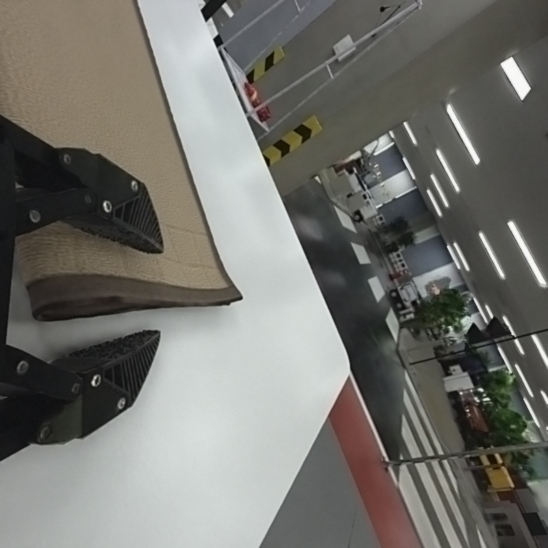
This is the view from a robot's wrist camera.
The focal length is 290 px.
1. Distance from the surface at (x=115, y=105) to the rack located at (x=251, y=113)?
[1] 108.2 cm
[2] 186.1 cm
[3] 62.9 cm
2
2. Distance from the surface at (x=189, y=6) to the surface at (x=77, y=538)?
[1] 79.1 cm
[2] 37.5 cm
1
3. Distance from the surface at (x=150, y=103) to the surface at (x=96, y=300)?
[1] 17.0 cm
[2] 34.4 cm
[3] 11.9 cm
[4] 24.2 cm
4
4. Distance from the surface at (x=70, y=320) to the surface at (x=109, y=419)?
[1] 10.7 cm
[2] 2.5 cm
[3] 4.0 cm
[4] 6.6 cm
4
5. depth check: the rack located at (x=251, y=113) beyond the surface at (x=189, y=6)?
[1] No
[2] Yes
2
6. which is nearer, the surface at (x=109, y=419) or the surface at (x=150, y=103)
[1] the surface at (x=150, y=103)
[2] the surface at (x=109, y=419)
2
